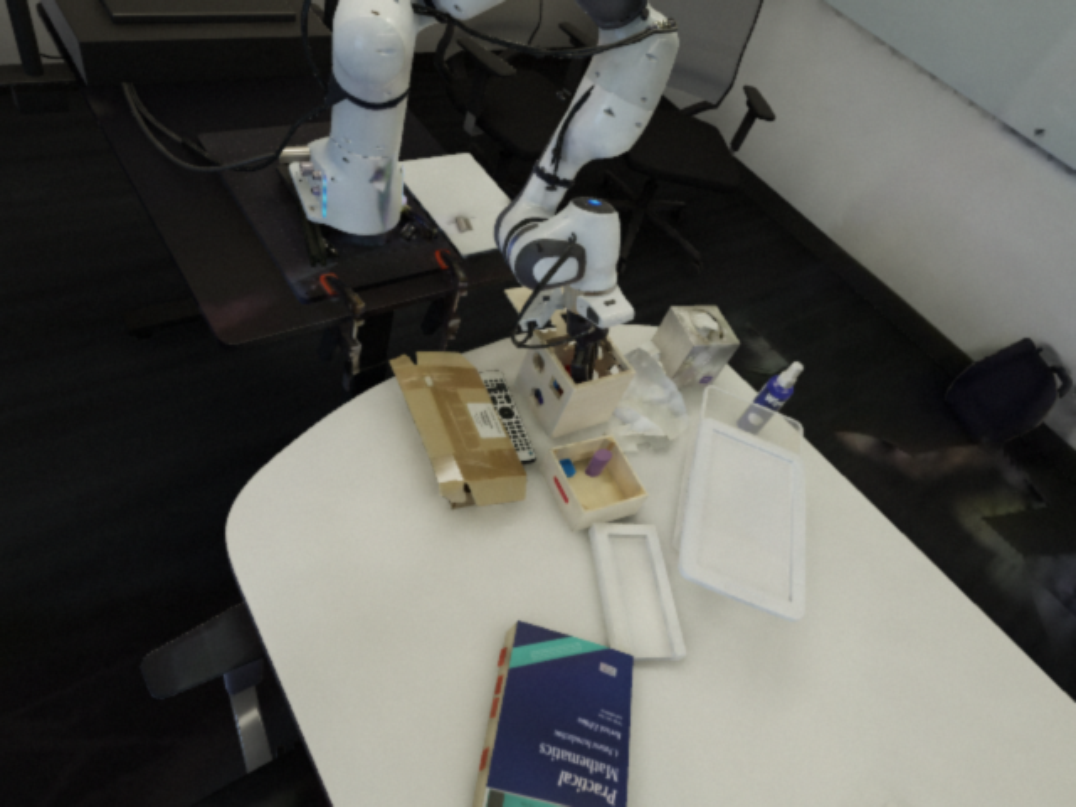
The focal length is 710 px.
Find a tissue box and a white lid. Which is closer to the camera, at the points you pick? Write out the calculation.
Tissue box: pixel (701, 355), depth ≈ 140.4 cm
White lid: pixel (629, 607), depth ≈ 110.2 cm
Comparison: 110.2 < 140.4
Closer: white lid
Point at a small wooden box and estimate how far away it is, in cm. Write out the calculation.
Position in the image: (614, 500)
Edge pixels: (573, 442), (613, 521)
Apparent span = √((613 - 573)² + (521 - 442)²) = 89 px
True span ≈ 14.9 cm
Depth = focal length × true span / apparent span = 710 × 14.9 / 89 = 118.9 cm
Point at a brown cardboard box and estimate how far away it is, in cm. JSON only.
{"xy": [481, 444], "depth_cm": 116.2}
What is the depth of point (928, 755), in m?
1.107
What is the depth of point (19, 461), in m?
1.748
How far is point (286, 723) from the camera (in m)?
1.555
